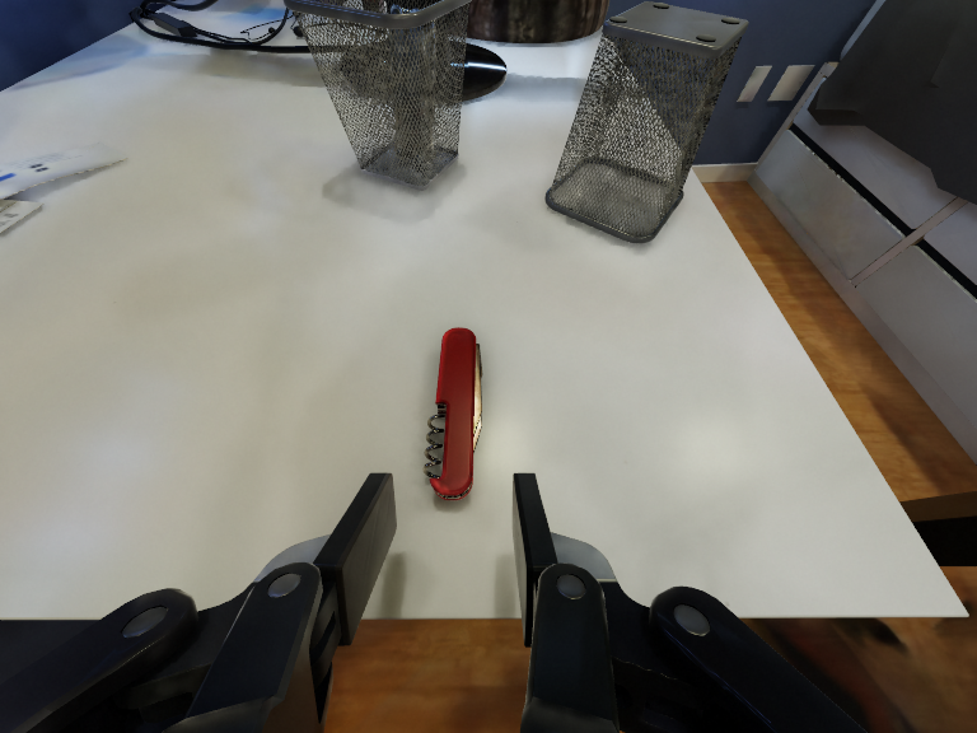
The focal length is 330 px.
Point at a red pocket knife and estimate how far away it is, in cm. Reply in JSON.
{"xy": [457, 348], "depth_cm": 17.9}
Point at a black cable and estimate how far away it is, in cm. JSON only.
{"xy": [300, 48], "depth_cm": 41.0}
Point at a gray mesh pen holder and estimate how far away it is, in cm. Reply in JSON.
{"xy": [417, 182], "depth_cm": 27.6}
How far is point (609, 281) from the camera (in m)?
0.231
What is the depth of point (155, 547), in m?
0.139
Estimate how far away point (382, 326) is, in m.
0.205
